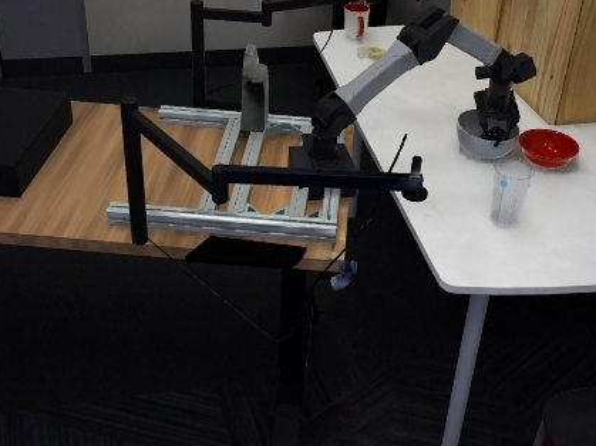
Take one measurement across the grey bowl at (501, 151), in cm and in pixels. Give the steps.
Actual size ≈ 14.7 cm
Opposite edges: (458, 140), (513, 148)
Apparent size = √((513 - 458)² + (148 - 140)²) = 56 px
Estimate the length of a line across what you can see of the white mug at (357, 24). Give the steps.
Actual size ≈ 14.0 cm
Opposite edges: (357, 2), (357, 41)
Apparent size = 41 - 2 = 39 px
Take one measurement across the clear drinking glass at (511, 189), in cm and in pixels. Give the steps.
Actual size ≈ 16.1 cm
Opposite edges: (509, 226), (514, 159)
Apparent size = √((514 - 509)² + (226 - 159)²) = 67 px
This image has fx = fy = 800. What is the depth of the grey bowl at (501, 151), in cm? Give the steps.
Distance from the camera = focal length × actual size / apparent size = 800 × 14.7 / 56 = 210.0 cm
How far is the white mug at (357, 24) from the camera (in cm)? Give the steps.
Distance from the camera = focal length × actual size / apparent size = 800 × 14.0 / 39 = 287.2 cm
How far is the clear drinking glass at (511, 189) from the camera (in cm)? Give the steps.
Distance from the camera = focal length × actual size / apparent size = 800 × 16.1 / 67 = 192.2 cm
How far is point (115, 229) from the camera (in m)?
1.74
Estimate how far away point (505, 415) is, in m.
2.33
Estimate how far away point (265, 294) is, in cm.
272.4
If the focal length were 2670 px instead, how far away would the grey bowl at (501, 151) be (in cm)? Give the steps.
Distance from the camera = focal length × actual size / apparent size = 2670 × 14.7 / 56 = 700.9 cm
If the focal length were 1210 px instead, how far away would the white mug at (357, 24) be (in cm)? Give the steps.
Distance from the camera = focal length × actual size / apparent size = 1210 × 14.0 / 39 = 434.4 cm
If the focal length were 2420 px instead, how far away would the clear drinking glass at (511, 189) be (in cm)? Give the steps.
Distance from the camera = focal length × actual size / apparent size = 2420 × 16.1 / 67 = 581.5 cm
